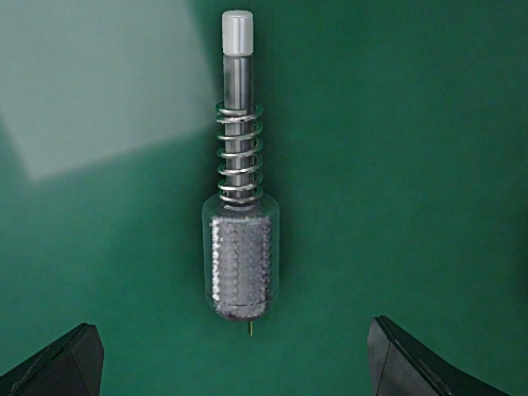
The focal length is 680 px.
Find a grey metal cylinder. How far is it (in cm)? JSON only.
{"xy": [243, 279], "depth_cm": 18.3}
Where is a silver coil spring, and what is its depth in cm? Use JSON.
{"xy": [226, 137], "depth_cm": 17.2}
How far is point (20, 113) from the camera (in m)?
0.184
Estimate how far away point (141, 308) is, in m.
0.211
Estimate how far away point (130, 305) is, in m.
0.211
